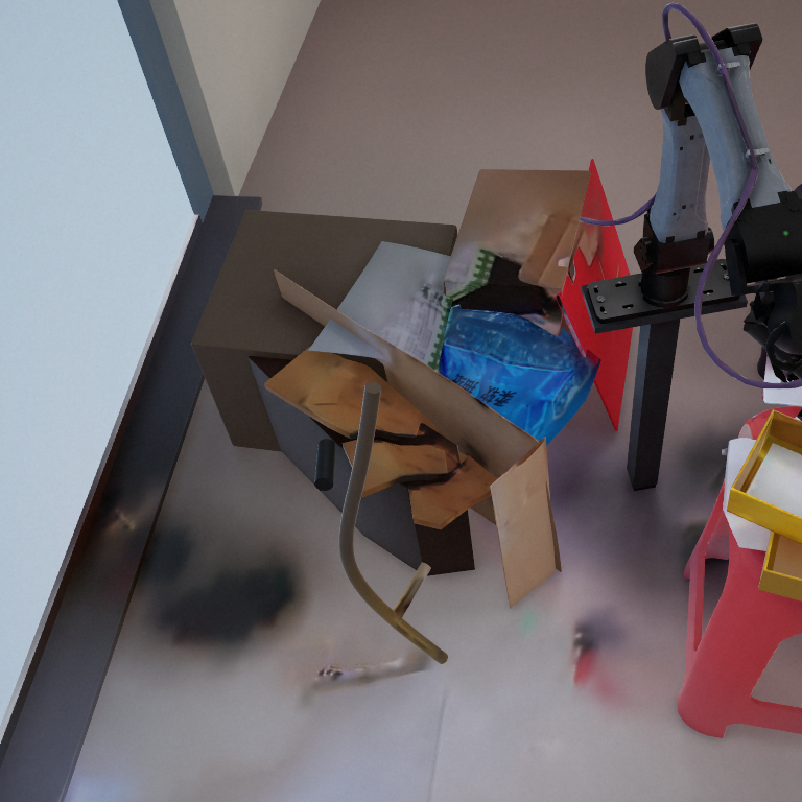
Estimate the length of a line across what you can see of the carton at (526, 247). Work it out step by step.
Real span: about 19.6 cm
Edge pixels: (456, 239), (572, 253)
Span in pixels = sqrt((572 - 456)^2 + (253 - 239)^2) = 117 px
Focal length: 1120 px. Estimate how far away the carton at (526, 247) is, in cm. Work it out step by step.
Depth = focal length * real span / span in pixels = 1120 * 19.6 / 117 = 187.6 cm
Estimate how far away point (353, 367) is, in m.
1.757
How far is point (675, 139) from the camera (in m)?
1.267
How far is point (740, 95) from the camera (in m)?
1.118
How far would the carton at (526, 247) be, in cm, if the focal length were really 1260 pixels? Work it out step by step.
Depth = focal length * real span / span in pixels = 1260 * 19.6 / 117 = 211.1 cm
